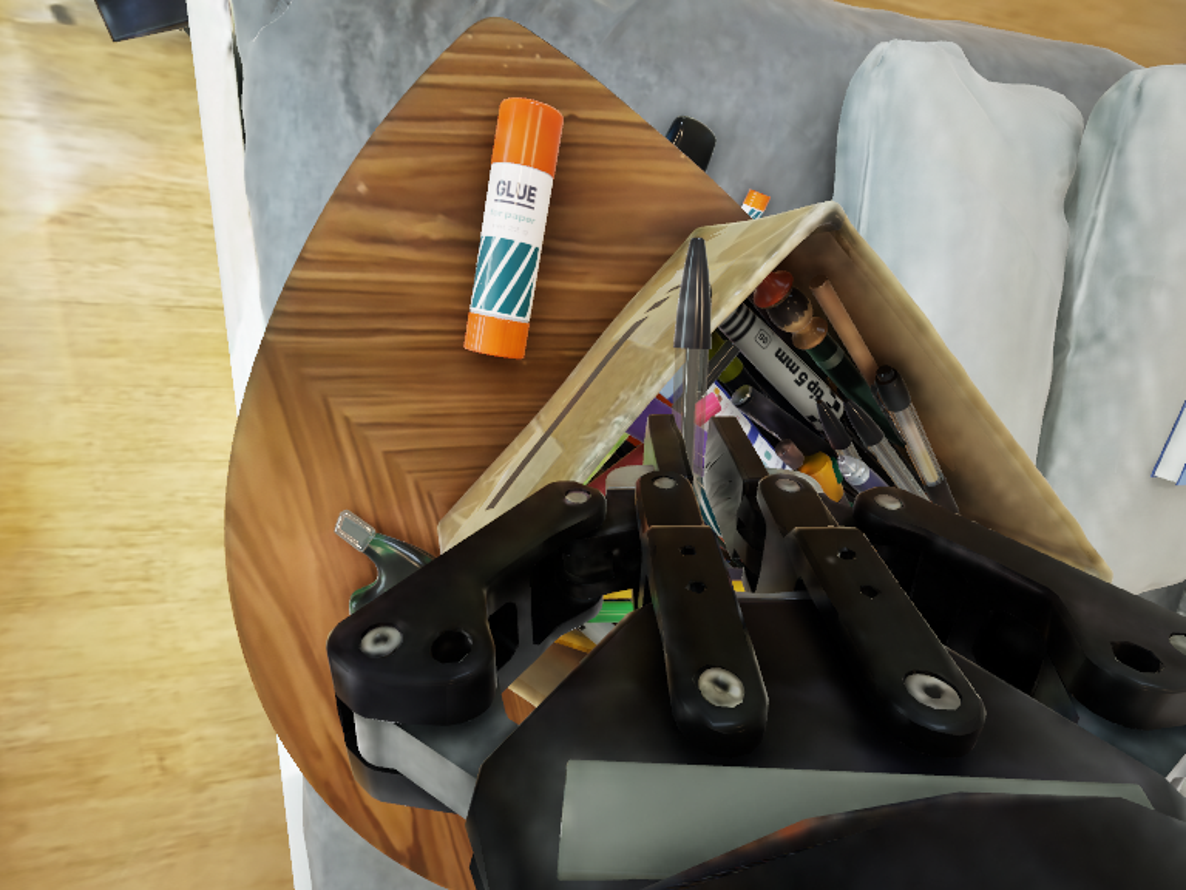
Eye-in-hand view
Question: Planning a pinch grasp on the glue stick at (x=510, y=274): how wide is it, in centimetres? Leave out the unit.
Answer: 2.6

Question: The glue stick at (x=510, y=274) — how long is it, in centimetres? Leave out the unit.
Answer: 7.8

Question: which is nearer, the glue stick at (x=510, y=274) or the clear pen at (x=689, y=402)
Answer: clear pen

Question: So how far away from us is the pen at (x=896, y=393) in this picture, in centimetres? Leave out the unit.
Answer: 26.9

